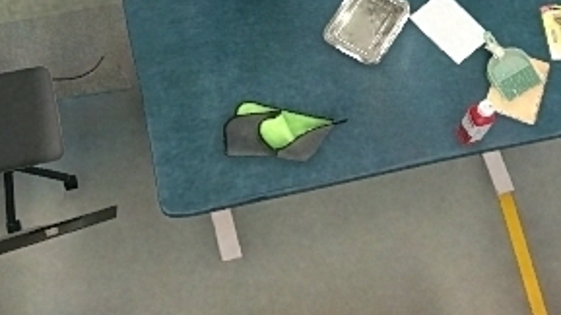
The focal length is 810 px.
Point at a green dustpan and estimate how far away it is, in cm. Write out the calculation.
Pixel: (505, 72)
Endpoints: (483, 32), (526, 91)
Size in pixels = √((526 - 483)² + (91 - 32)²) = 73 px
True size ≈ 21.3 cm
Depth = focal length · true size / size in pixels = 810 · 21.3 / 73 = 236.3 cm
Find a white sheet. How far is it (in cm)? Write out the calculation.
Pixel: (457, 39)
Endpoints: (427, 4), (473, 50)
Size in pixels = √((473 - 427)² + (50 - 4)²) = 65 px
True size ≈ 20.0 cm
Depth = focal length · true size / size in pixels = 810 · 20.0 / 65 = 249.2 cm
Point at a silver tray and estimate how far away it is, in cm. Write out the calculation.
Pixel: (373, 30)
Endpoints: (341, 5), (395, 38)
Size in pixels = √((395 - 341)² + (38 - 5)²) = 63 px
True size ≈ 18.8 cm
Depth = focal length · true size / size in pixels = 810 · 18.8 / 63 = 241.7 cm
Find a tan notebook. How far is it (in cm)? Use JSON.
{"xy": [515, 107], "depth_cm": 233.7}
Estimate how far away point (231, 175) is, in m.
2.177
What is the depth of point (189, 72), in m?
2.284
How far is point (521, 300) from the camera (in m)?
2.912
